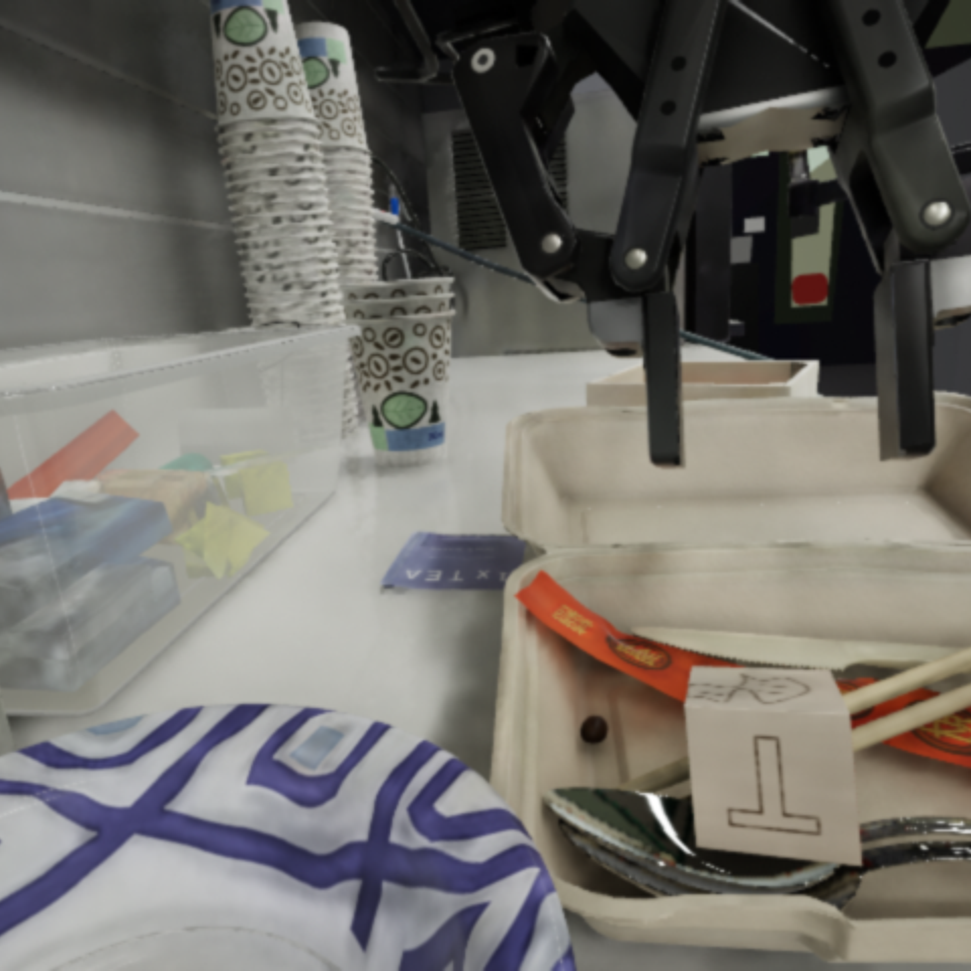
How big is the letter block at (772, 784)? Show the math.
Actual size ≈ 3.9 cm
Opposite edges: (763, 667), (779, 857)
Apparent size = √((779 - 763)² + (857 - 667)²) = 191 px
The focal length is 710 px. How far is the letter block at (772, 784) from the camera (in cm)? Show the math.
Distance from the camera = focal length · actual size / apparent size = 710 · 3.9 / 191 = 14.5 cm
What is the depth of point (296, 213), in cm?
61.0
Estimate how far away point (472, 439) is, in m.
0.642
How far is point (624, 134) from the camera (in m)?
1.242
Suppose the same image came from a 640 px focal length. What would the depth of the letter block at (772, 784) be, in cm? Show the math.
Distance from the camera = focal length · actual size / apparent size = 640 · 3.9 / 191 = 13.1 cm
